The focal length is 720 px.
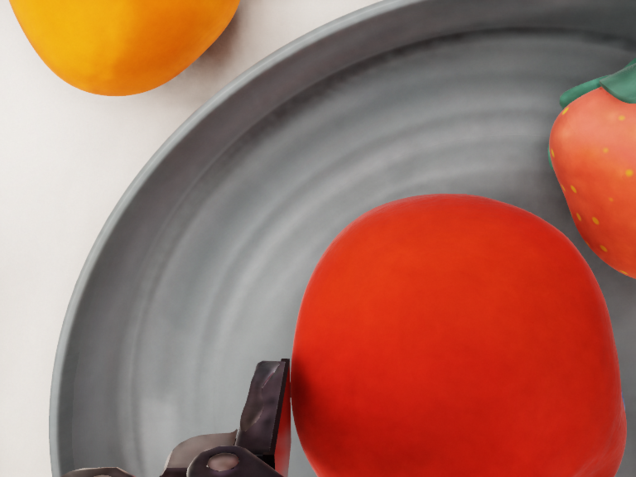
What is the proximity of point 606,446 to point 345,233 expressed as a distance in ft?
0.235

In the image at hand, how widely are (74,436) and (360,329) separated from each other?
9.7 cm

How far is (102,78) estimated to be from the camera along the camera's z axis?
0.165m

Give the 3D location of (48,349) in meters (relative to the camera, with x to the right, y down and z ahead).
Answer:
(-0.084, 0.035, 0.225)

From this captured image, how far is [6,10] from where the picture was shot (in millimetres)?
199

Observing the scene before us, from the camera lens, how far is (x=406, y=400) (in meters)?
0.137

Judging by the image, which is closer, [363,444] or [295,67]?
[363,444]

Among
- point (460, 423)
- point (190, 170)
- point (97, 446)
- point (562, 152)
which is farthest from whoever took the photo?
point (97, 446)

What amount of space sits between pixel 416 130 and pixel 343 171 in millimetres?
23

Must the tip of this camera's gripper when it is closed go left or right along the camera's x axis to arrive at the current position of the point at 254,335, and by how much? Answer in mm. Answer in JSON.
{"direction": "left", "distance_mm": 56}

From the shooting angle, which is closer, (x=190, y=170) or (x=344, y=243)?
(x=344, y=243)

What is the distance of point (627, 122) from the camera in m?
0.152

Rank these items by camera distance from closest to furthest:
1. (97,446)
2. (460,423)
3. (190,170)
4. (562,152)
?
(460,423), (562,152), (190,170), (97,446)

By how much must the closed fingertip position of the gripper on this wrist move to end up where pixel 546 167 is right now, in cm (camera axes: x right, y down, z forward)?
(2.6, -5.1, 2.7)

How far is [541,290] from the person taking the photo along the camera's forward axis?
13.9 cm

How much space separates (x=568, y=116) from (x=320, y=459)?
93 mm

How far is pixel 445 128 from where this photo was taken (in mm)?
195

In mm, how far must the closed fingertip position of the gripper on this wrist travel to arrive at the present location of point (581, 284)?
38

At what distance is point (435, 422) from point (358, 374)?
1.8cm

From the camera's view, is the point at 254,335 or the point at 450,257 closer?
the point at 450,257

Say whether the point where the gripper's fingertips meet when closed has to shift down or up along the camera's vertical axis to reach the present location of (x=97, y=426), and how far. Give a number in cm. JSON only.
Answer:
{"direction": "down", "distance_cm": 2.2}

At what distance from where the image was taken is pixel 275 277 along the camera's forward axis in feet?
0.682

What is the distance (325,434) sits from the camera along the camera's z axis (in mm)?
148

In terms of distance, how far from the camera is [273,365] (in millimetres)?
150

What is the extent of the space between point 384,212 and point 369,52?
4.3cm

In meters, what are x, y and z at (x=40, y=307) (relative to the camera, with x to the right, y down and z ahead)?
(-0.085, 0.021, 0.221)

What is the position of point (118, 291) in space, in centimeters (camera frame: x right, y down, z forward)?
(-5.4, 1.4, 19.3)
